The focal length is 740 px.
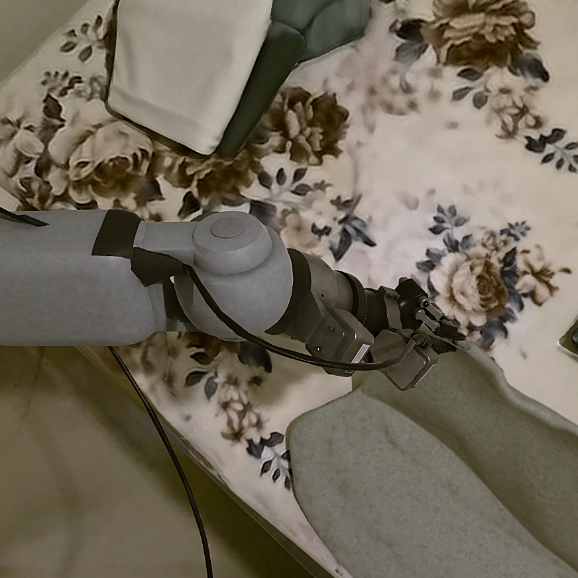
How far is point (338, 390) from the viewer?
1.001m

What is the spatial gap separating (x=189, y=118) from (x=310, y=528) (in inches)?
24.66

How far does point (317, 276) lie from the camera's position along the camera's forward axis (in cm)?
60.4

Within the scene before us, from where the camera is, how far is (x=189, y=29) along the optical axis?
3.709 ft

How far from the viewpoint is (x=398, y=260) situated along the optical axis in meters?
1.041

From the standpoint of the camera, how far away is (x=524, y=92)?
110.2 centimetres

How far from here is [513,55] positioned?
1.134 meters

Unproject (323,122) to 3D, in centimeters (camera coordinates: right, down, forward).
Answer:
(5.3, -25.9, 116.1)

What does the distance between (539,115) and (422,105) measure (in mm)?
170

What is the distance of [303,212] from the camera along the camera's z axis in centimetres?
110.5

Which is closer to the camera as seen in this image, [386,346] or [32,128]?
[386,346]

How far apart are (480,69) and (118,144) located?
1.922ft

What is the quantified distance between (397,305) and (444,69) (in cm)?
59.6

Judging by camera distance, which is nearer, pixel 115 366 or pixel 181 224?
pixel 181 224

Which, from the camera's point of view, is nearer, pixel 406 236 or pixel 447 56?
pixel 406 236

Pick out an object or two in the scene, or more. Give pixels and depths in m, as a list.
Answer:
- folded white cloth (196, 90): 1.133 m

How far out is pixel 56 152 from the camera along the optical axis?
4.058 ft

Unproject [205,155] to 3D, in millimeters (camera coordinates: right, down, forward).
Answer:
(-134, -213, 1182)
